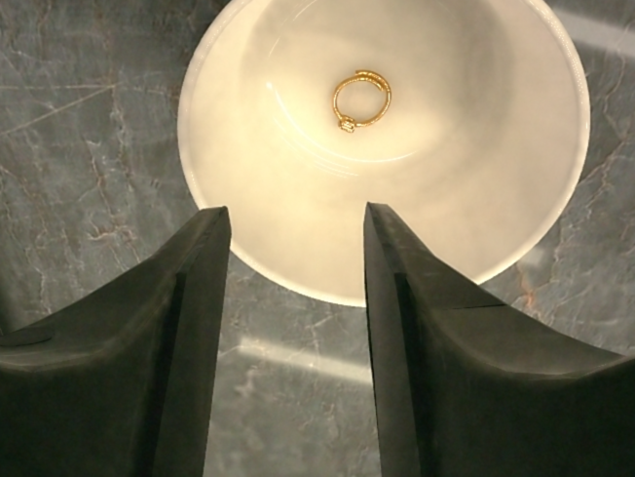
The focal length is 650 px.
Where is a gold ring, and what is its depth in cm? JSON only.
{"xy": [366, 75], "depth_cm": 23.4}
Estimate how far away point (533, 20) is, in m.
0.171
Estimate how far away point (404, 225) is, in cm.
12.7
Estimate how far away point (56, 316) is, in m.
0.084
